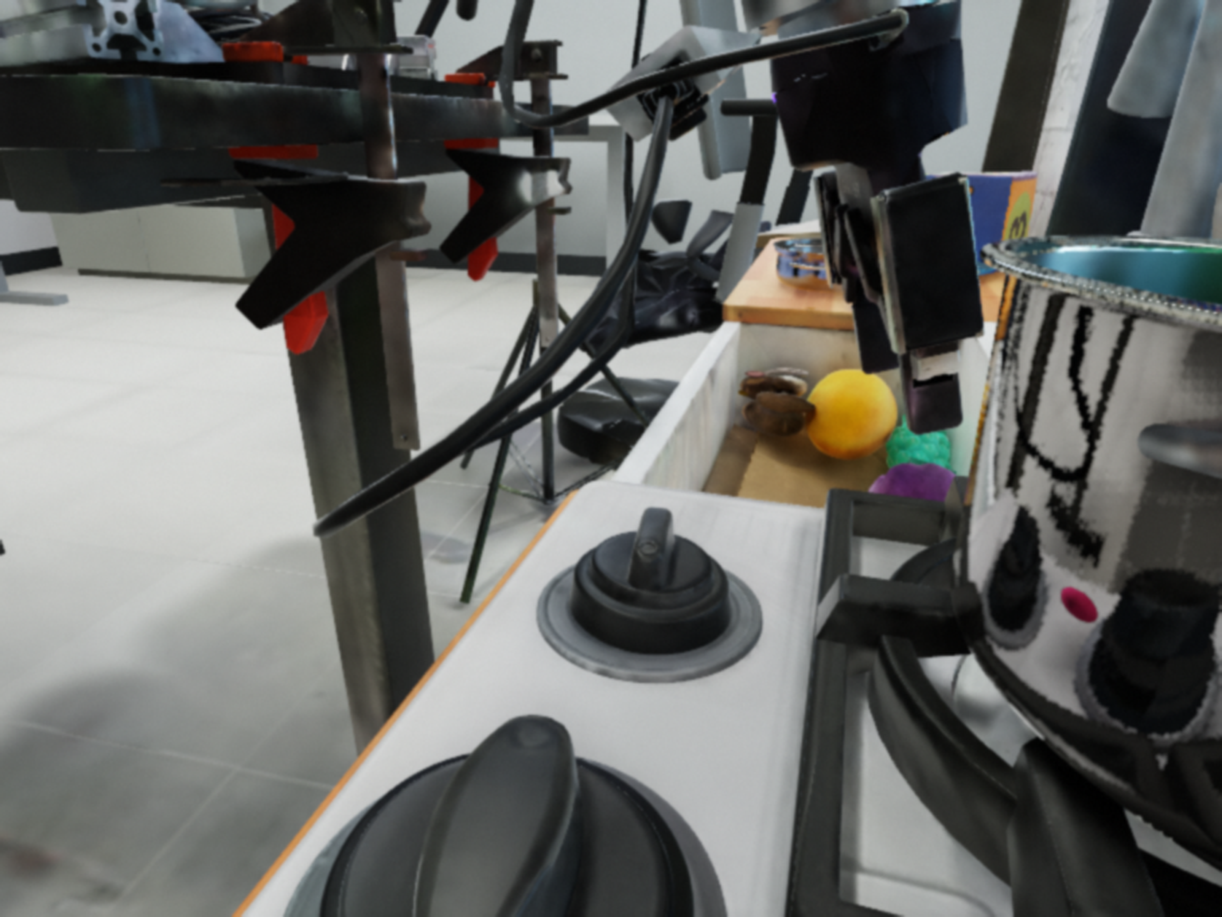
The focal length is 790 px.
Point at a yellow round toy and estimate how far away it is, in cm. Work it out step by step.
Location: (844, 397)
Endpoints: (851, 369), (851, 460)
Span in the image = 460 - 369 = 91 px
Actual span ≈ 6.0 cm
Depth = focal length * actual span / span in the image = 790 * 6.0 / 91 = 52.1 cm
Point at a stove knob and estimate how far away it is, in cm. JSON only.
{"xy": [651, 597], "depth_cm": 16.1}
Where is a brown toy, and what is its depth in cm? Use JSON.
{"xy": [764, 389], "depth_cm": 53.6}
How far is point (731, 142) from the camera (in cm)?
164.3
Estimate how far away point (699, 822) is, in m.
0.124
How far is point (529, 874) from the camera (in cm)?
9.1
